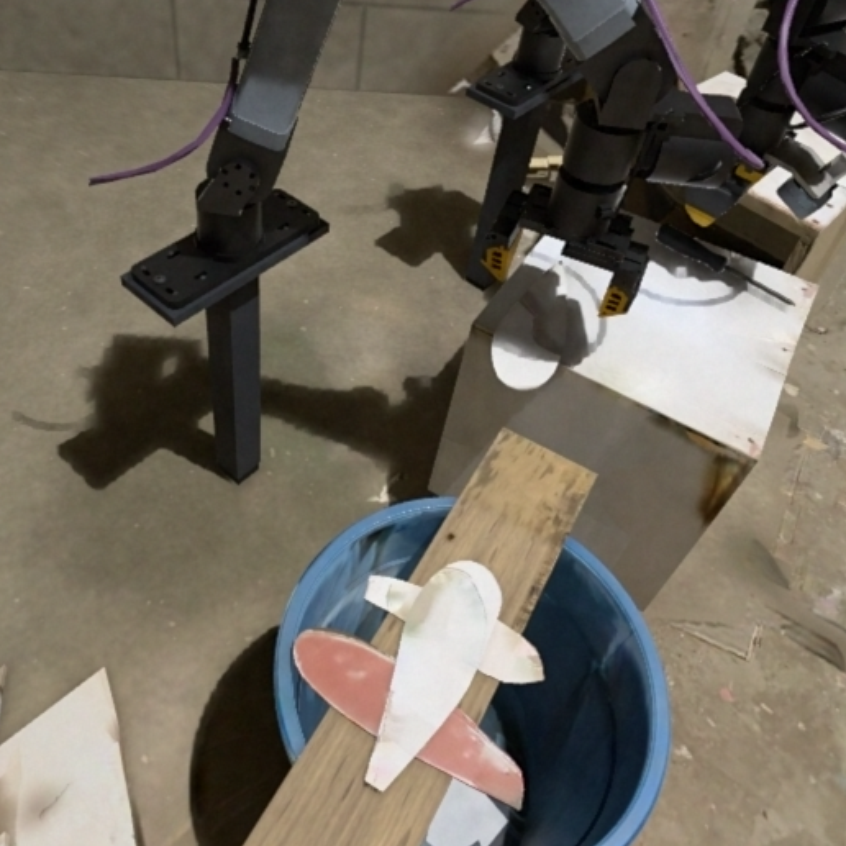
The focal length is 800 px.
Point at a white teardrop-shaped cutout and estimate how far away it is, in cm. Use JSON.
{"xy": [464, 622], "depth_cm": 63.9}
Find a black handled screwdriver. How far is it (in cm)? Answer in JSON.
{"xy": [695, 251], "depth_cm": 93.9}
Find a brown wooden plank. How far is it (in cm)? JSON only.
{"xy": [353, 827], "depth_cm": 53.9}
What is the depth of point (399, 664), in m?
0.612
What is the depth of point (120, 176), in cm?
69.7
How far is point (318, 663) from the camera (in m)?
0.611
